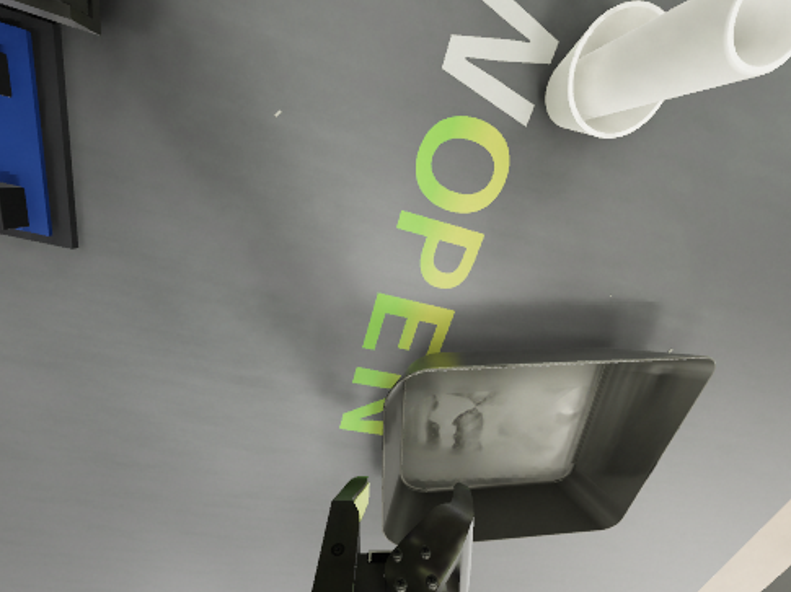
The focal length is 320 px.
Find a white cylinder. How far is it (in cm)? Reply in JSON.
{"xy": [733, 10], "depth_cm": 6.4}
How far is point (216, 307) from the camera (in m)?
0.144
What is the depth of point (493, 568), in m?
0.243
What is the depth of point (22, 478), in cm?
17.0
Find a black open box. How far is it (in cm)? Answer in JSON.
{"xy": [602, 423], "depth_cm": 18.4}
